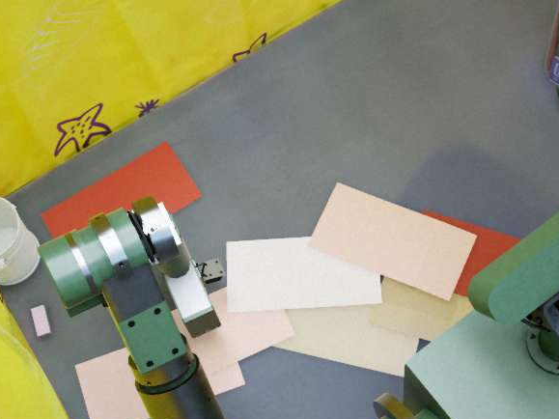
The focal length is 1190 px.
**Question:** how far away is the peach envelope at 384,237 from the camera in this shot
**Answer:** 1.71 meters

**Question:** quick q: the white envelope at 303,269 under 0.7 meters from the cam?
**Answer:** No

**Question:** Depth to the point at 418,200, please.
**Answer:** 1.73 meters

**Question:** How far away does the point at 449,387 sit from the point where this was shot?
**Answer:** 1.18 meters

**Question:** Quick one: depth of the beige envelope at 337,330?
**Answer:** 1.67 meters

**Question:** What distance separates the point at 271,166 from the camera?
**Answer:** 1.78 meters

**Question:** How far is the point at 361,108 from where the picture was taken?
**Answer:** 1.80 meters

**Question:** distance camera the point at 125,394
**Answer:** 1.66 meters

